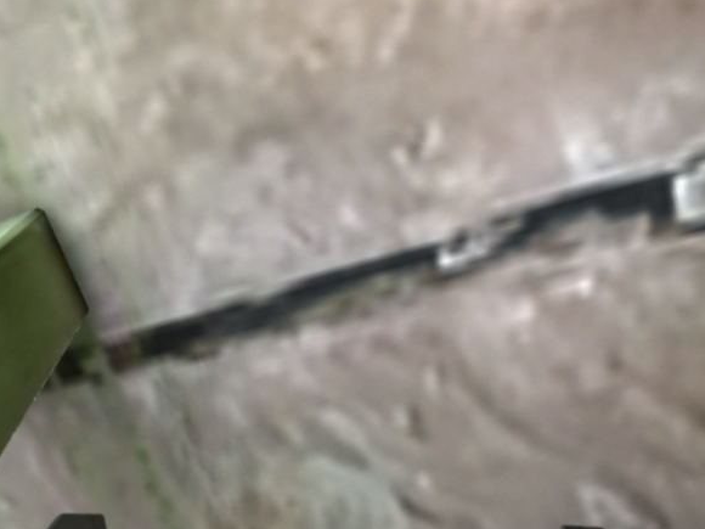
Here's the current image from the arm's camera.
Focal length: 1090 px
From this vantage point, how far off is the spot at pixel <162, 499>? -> The z-distance from the camera to the spot at pixel <162, 499> is 31.8 centimeters.
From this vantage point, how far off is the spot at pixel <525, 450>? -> The z-distance from the camera to the spot at pixel <525, 450> is 29.5 centimeters.
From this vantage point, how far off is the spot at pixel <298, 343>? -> The z-distance from the camera to the spot at pixel <298, 343> is 29.2 centimeters.
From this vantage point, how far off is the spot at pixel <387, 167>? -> The z-distance from the camera to the spot at pixel <387, 167> is 26.9 centimeters.
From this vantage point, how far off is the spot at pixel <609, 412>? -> The z-distance from the camera to the spot at pixel <609, 412> is 28.7 centimeters.
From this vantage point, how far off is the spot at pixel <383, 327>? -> The z-distance from the camera to the spot at pixel <383, 327> is 28.7 centimeters.
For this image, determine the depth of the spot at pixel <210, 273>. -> Seen from the camera, the spot at pixel <210, 273> lies at a depth of 28.7 centimeters.
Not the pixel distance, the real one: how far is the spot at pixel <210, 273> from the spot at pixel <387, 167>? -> The spot at pixel <387, 167> lies at a distance from the spot at pixel <210, 273> of about 5.6 centimeters.
